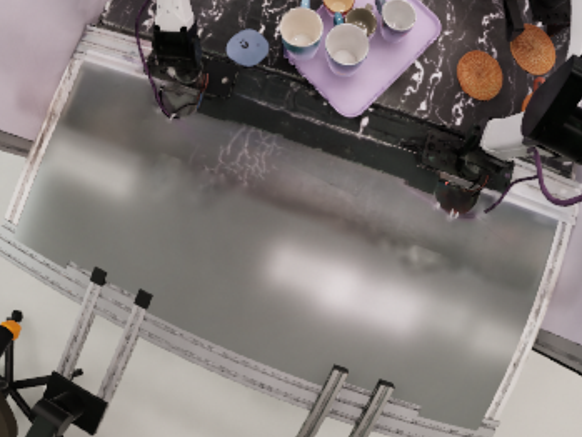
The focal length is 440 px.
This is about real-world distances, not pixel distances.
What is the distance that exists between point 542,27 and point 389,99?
43.1 cm

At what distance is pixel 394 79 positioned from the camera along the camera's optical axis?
0.851m

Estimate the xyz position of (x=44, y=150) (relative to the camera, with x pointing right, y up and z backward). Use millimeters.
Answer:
(-565, 142, -899)

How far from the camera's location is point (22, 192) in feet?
2.996

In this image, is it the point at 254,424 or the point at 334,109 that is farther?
the point at 254,424

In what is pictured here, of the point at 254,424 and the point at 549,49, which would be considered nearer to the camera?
the point at 549,49

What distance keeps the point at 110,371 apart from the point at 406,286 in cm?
63.1

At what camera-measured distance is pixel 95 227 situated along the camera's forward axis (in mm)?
885

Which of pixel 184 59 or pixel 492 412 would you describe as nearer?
pixel 184 59

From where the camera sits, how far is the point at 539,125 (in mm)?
455

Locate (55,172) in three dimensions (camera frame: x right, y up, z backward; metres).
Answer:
(-0.524, 0.090, -0.891)

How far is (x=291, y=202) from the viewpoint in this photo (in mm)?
872

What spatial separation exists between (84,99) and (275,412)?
1.325m

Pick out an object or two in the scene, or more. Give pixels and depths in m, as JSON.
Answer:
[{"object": "light blue cup", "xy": [302, 25], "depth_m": 0.833}, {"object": "grey blue cup", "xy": [402, 10], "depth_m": 0.811}, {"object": "woven brown coaster", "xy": [476, 74], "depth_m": 0.854}, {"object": "teal blue cup", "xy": [352, 42], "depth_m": 0.825}]

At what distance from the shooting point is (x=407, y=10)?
799 mm

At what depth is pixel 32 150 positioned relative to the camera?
90.0cm

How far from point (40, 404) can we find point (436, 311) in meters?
0.807

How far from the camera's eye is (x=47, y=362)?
1.656m
